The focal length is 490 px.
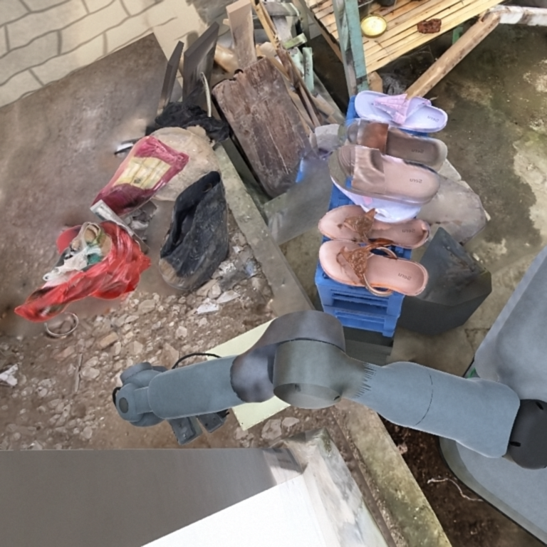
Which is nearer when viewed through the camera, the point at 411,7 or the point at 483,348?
the point at 483,348

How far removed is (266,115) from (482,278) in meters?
0.73

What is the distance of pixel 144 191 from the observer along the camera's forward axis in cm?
115.9

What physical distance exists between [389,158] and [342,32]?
0.37 meters

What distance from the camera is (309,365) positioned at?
1.922 feet

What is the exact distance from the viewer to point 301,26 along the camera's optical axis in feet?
6.00

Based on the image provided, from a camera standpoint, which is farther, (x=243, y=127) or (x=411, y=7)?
(x=411, y=7)

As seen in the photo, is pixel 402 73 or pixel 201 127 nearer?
pixel 201 127

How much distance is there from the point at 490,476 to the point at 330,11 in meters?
1.39

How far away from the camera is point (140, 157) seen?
1174 millimetres

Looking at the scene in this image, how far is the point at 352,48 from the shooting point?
3.650 feet

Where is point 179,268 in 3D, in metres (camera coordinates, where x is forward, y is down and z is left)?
(1.191, -0.013, 0.229)

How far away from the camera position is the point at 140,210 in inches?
52.97

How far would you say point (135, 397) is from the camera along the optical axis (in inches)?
31.50

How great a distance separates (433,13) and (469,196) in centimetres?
55.7

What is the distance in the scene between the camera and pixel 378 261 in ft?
2.82

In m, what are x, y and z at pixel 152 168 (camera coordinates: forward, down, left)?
(1.143, -0.246, 0.284)

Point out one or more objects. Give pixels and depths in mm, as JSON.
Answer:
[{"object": "red plastic bag", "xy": [101, 271], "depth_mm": 1145}, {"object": "peach sandal", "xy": [333, 261], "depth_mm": 874}, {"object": "black bag", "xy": [181, 263], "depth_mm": 1187}, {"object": "green wooden beam", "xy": [355, 79], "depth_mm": 1197}, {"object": "brown plank", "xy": [253, 131], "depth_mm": 1390}]
